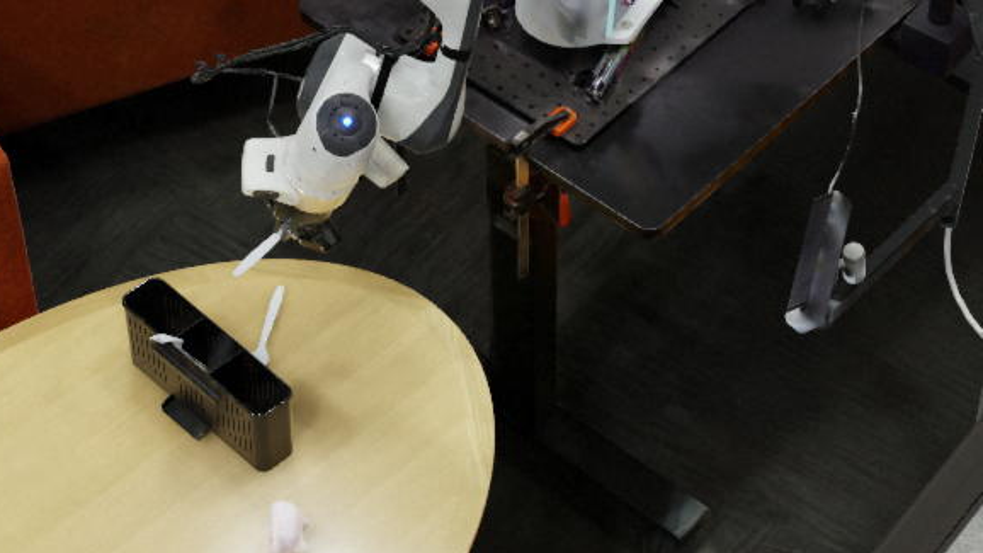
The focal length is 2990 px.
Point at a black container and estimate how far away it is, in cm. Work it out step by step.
Location: (235, 409)
Edges: (124, 295), (292, 439)
Size in pixels = √((292 - 124)² + (439 - 295)²) = 221 px
Physical size ≈ 28.0 cm
Depth = focal length × physical size / size in pixels = 2990 × 28.0 / 221 = 378.8 cm
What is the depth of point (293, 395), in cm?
368.6
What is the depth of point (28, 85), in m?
4.437
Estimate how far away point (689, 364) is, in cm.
440.8
